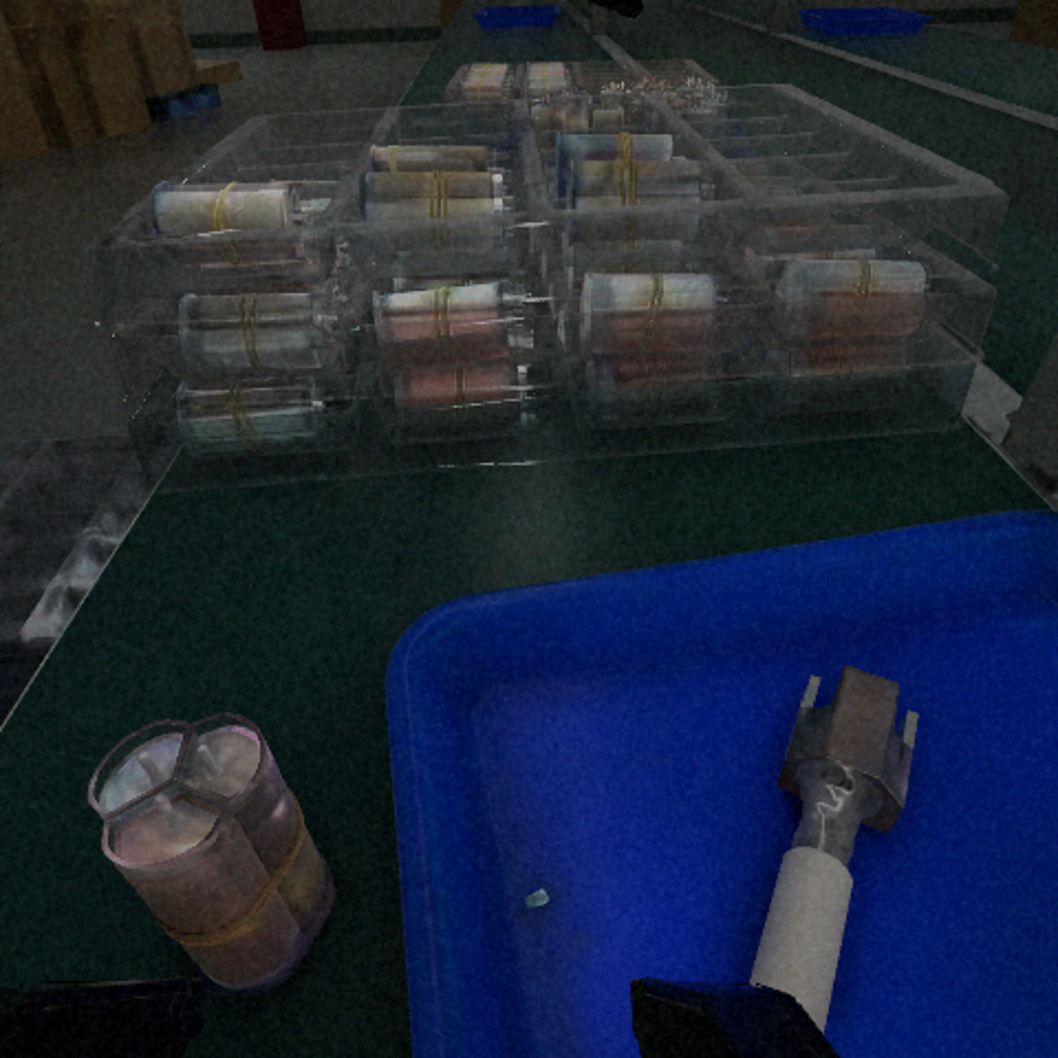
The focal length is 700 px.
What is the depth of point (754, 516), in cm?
30.1
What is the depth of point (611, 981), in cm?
16.3
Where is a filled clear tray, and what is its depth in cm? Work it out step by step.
Position in the image: (858, 333)
Edge pixels: (119, 370), (989, 318)
Apparent span = sqrt((989 - 119)**2 + (370 - 318)**2) = 872 px
Real span ~ 39.0 cm
Distance = focal length * real span / apparent span = 700 * 39.0 / 872 = 31.3 cm
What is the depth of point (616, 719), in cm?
21.7
